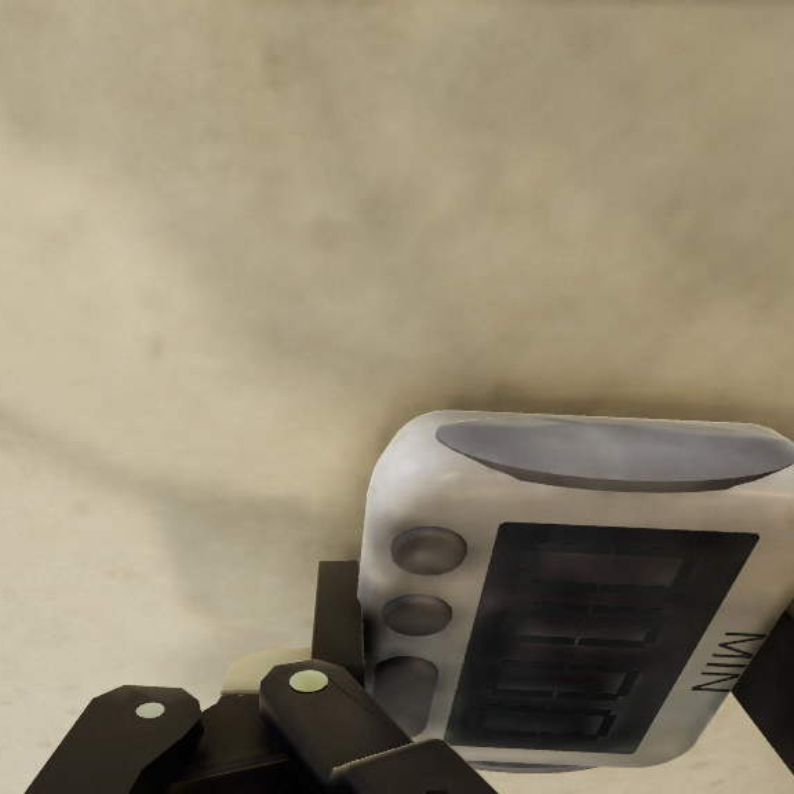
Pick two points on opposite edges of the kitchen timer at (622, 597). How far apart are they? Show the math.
Real span ≈ 6.1 cm
Edge pixels: (358, 586), (788, 605)
Span in pixels = √((788 - 358)² + (605 - 586)²) = 430 px
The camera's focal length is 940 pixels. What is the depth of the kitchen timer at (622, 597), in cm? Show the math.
Distance from the camera = focal length × real span / span in pixels = 940 × 6.1 / 430 = 13.3 cm
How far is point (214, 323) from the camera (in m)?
0.13
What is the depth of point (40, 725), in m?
0.21
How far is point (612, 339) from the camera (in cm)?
13.1
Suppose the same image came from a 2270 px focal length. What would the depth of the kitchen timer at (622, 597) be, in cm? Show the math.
Distance from the camera = focal length × real span / span in pixels = 2270 × 6.1 / 430 = 32.2 cm
